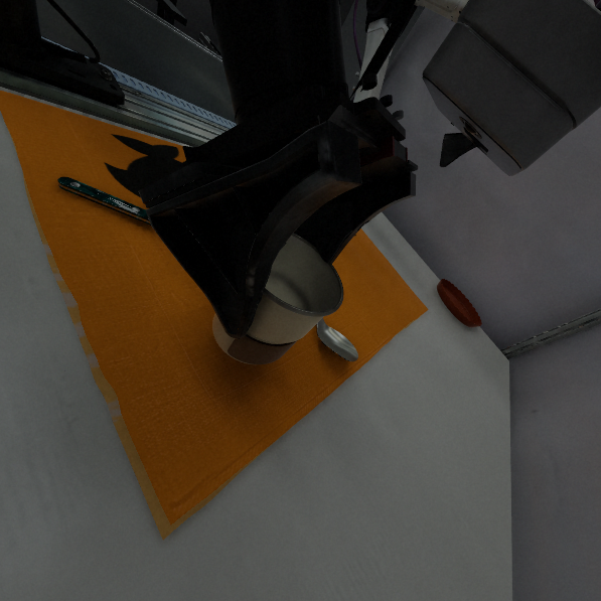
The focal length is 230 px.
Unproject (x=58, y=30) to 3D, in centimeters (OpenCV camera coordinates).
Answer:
(-34.5, -39.0, 39.2)

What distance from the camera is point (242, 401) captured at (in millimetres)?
191

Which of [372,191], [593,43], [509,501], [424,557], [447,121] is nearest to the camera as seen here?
[593,43]

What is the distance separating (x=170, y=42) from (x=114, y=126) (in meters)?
0.530

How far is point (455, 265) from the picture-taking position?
783 millimetres

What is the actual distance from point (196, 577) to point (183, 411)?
3.50 inches

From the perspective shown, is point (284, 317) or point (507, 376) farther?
point (507, 376)

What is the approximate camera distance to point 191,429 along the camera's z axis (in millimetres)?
164

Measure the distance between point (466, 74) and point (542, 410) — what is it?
645 mm

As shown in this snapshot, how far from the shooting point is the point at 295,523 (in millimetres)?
160

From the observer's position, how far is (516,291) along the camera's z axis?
675 millimetres

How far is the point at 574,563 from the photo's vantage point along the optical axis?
203 millimetres

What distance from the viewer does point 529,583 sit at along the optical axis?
0.698 ft

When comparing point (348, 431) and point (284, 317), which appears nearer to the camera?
point (284, 317)

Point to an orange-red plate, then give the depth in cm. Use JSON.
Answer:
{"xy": [456, 304], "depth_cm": 68.2}

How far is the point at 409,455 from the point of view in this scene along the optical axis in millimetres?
245

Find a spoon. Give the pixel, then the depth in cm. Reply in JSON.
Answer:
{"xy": [341, 342], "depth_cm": 28.6}

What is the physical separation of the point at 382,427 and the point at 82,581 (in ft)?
0.796

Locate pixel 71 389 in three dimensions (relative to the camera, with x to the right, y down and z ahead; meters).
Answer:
(-0.137, 0.056, 0.152)
